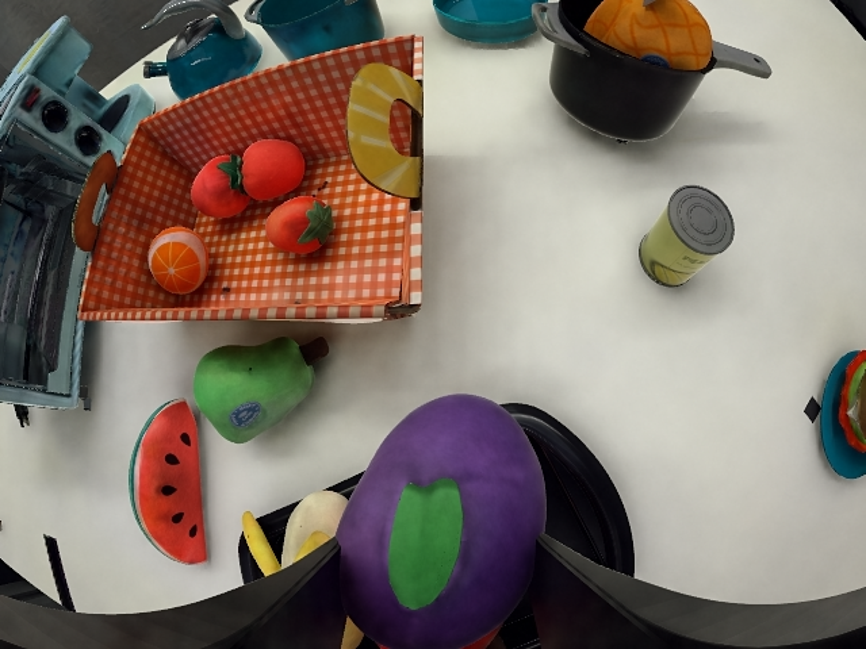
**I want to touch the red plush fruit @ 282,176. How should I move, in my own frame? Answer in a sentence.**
Relative to the gripper's fingertips, the red plush fruit @ 282,176 is positioned 4.5 inches to the left, 3.1 inches up and 8.8 inches forward.

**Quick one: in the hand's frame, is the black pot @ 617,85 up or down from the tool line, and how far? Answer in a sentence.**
To bring the jaws onto the black pot @ 617,85 vertically in the wrist view, the gripper should travel 5.7 inches up.

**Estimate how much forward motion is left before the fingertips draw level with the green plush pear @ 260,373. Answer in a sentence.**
The approach-axis offset between the TCP and the green plush pear @ 260,373 is 4.8 inches.

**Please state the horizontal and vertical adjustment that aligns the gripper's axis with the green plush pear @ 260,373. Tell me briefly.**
Move 4.2 inches to the left and 1.1 inches down.

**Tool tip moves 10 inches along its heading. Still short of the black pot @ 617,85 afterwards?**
no

